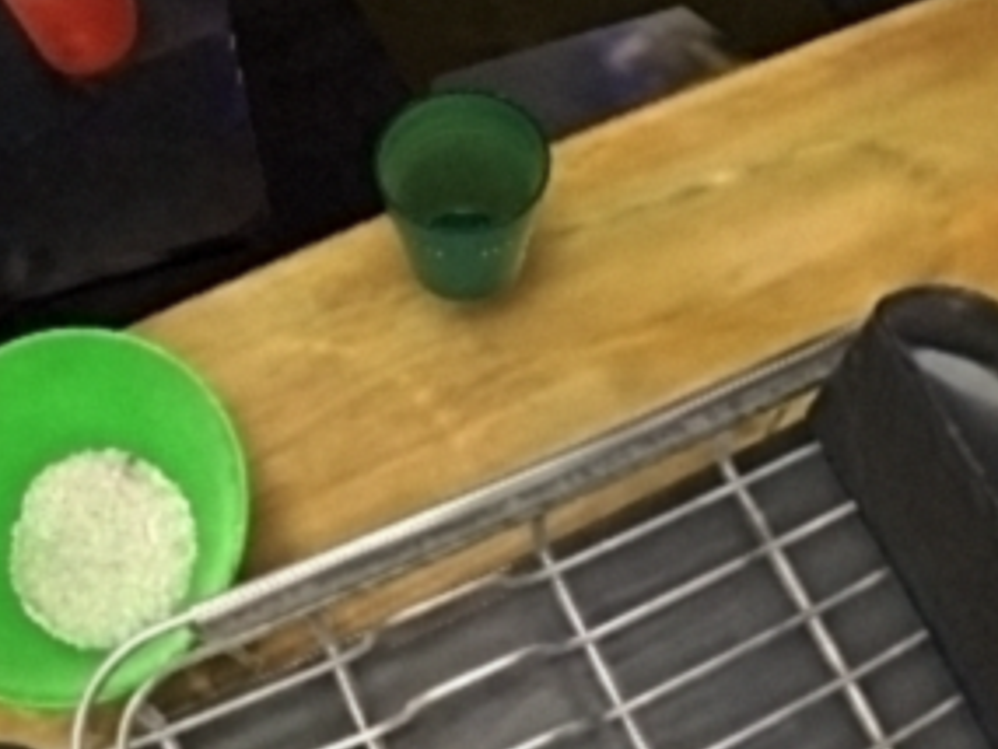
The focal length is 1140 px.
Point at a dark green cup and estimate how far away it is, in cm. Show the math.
Pixel: (456, 176)
Opposite edges: (462, 87), (462, 301)
Apparent size = 301 - 87 = 214 px
True size ~ 9.8 cm
Distance = focal length * true size / apparent size = 1140 * 9.8 / 214 = 52.2 cm
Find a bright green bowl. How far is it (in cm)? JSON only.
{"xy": [12, 400], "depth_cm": 46.0}
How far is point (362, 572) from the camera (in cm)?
39.1
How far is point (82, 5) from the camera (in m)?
0.527
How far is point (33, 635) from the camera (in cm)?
44.7
